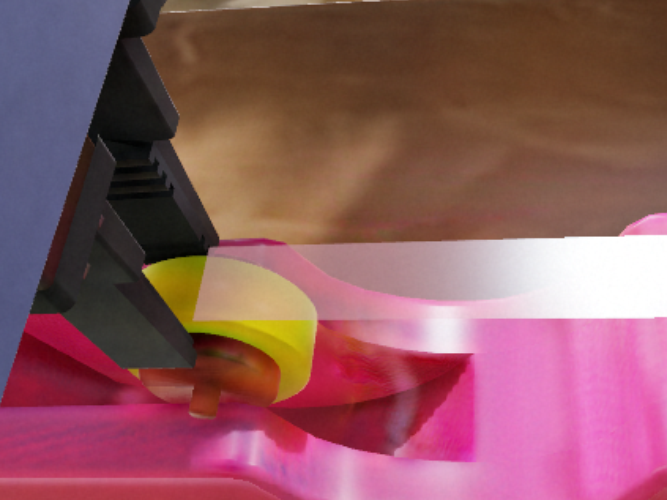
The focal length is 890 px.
(1) Let me know the depth of the yellow tape roll located at x=256, y=305. I need it in centimeters. No need to be exact.
Solution: Approximately 18cm.
(2) The surface at x=625, y=183 or the surface at x=144, y=60: which one is nearer the camera?
Solution: The surface at x=144, y=60.
(3) Distance from the yellow tape roll located at x=256, y=305 to the surface at x=625, y=183? I need it in centimeters. No need to be exact.
Solution: Approximately 18cm.
